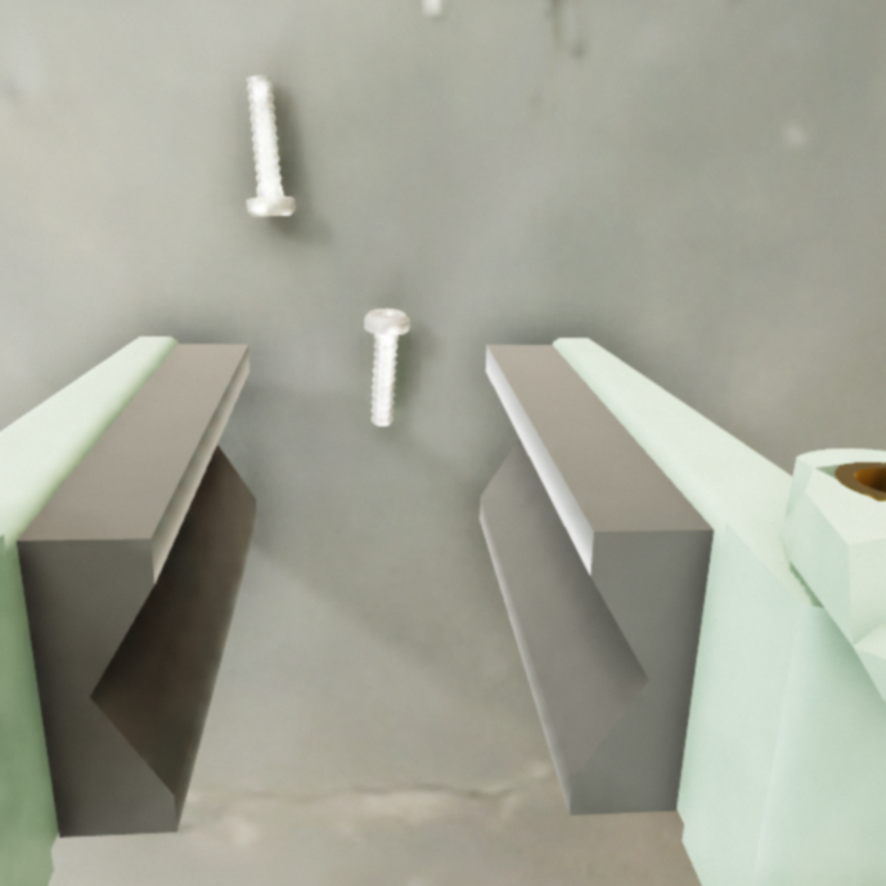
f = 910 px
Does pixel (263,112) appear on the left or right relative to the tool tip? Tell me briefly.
Left.
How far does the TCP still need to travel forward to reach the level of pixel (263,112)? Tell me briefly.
I'd say 8mm.
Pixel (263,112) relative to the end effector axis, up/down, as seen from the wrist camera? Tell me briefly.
Offset is 35mm up.
